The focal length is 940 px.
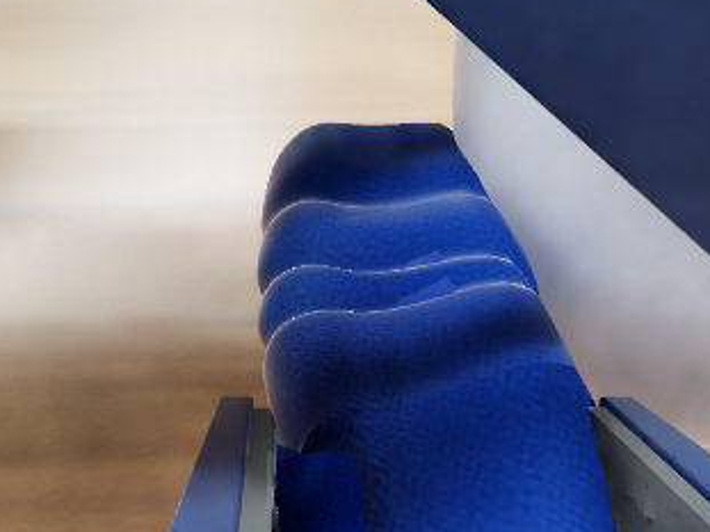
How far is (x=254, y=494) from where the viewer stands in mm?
80

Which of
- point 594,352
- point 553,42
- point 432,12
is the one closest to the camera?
point 553,42

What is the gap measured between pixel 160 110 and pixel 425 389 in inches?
9.53

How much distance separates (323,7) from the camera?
16.82 inches

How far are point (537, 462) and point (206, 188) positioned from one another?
20.3 cm

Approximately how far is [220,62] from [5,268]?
6.05 inches

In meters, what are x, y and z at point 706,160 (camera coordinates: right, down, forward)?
(0.036, -0.011, 0.099)

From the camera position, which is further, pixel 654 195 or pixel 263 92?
pixel 263 92

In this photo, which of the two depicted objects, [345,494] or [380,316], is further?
[380,316]

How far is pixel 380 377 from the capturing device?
115 millimetres

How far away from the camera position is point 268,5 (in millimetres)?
428

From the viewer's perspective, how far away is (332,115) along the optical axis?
33.2 centimetres

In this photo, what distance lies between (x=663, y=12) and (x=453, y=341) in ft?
0.153

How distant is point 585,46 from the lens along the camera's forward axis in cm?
8.7

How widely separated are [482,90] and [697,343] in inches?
1.85

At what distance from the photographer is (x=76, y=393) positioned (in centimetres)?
20.5

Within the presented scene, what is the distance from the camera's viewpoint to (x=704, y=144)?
0.098m

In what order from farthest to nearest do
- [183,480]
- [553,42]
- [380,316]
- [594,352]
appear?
[183,480] → [594,352] → [380,316] → [553,42]

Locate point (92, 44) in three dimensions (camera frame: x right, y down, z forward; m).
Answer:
(-0.108, -0.091, 0.382)

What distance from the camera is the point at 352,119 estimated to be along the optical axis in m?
0.329

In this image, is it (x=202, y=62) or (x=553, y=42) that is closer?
(x=553, y=42)

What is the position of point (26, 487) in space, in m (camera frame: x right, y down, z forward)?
(-0.065, 0.044, 0.182)

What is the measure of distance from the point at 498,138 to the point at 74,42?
0.290 m
